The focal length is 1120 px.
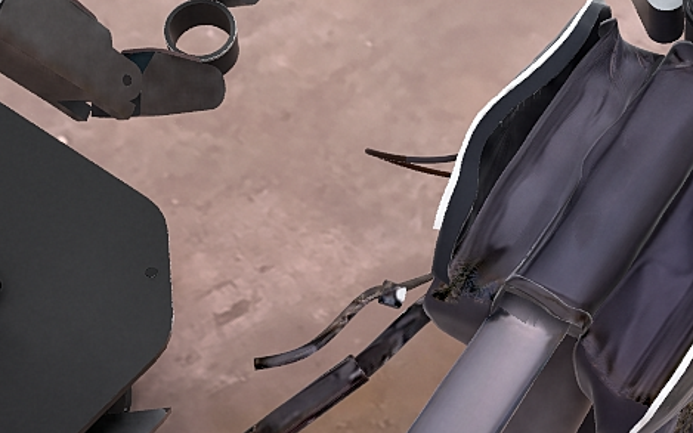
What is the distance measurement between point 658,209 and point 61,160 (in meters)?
0.83

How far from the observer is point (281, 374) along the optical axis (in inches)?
54.80

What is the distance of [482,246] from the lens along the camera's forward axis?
59.0 centimetres

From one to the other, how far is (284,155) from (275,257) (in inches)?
7.11

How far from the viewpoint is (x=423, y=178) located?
161.1cm

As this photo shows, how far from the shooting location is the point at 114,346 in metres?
1.10

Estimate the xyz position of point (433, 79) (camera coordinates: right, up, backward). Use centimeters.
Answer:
(13.6, 21.4, -173.9)

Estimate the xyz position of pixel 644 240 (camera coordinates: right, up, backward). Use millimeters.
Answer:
(153, -12, -573)

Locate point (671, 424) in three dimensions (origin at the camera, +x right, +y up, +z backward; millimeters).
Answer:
(219, -140, -755)

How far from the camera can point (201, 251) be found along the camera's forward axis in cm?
150.4

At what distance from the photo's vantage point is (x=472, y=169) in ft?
1.90

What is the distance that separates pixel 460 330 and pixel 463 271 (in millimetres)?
49

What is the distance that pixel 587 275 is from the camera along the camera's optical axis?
566 mm

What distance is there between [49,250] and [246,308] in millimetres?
342

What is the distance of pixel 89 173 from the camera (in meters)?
1.24

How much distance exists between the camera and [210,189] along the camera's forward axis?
5.166 feet

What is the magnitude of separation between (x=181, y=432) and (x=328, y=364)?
19.9 cm
